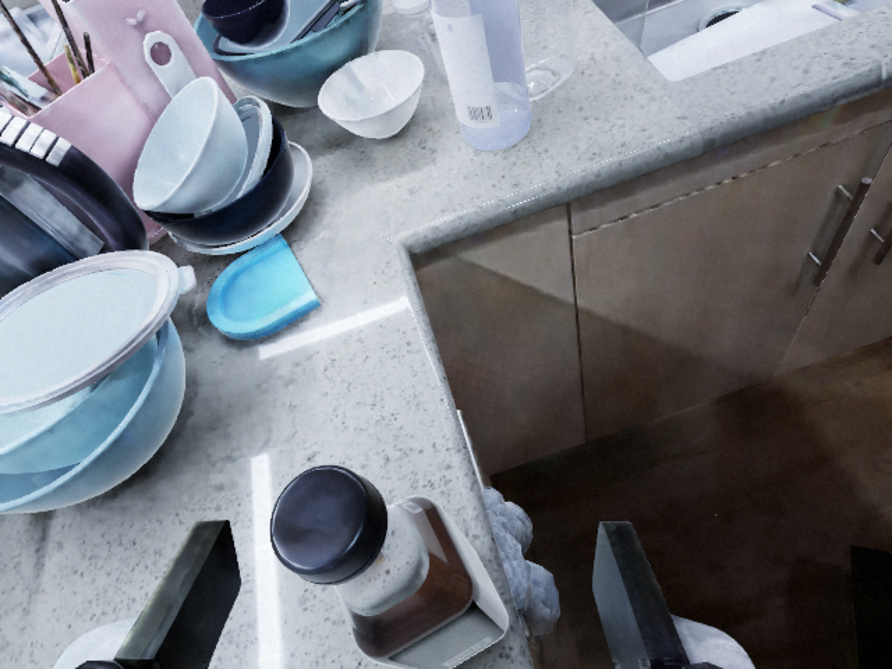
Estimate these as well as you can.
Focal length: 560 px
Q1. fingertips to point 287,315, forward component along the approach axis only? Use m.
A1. approx. 0.389 m

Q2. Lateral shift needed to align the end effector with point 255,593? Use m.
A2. left: 0.132 m

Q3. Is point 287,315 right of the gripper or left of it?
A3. left

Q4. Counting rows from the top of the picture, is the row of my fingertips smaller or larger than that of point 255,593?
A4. smaller

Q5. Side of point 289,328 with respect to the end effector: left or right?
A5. left

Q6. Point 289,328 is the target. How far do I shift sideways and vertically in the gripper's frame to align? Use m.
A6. left: 0.145 m; down: 0.099 m

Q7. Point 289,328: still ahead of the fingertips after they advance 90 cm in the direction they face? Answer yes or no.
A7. no

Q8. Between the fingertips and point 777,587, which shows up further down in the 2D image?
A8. point 777,587

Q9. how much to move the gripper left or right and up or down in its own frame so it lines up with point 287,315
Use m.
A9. left: 0.144 m; down: 0.085 m

